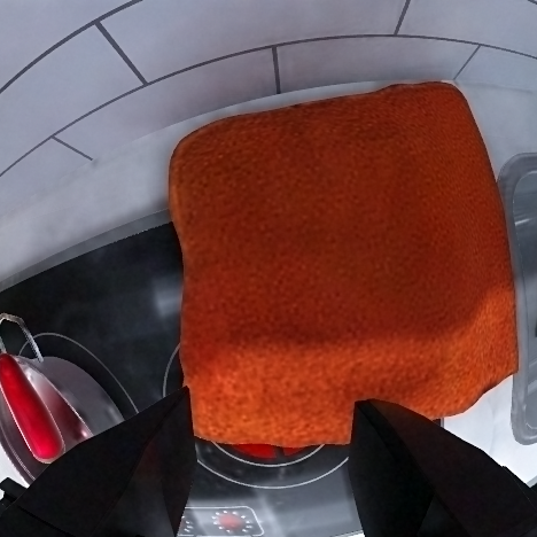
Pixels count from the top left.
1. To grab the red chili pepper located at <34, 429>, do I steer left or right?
left
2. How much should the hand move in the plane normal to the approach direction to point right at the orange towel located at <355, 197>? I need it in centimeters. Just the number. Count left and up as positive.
-2.8, +6.9
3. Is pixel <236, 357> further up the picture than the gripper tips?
yes
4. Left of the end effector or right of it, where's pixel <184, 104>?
left
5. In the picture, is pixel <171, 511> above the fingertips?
no
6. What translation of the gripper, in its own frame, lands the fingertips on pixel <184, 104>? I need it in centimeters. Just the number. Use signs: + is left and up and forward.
+4.0, +11.6, +4.2
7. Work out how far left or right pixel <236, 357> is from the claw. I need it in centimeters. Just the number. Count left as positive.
+1.4
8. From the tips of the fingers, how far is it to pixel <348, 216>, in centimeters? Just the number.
7.5
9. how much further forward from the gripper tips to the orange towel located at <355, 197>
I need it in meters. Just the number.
0.034
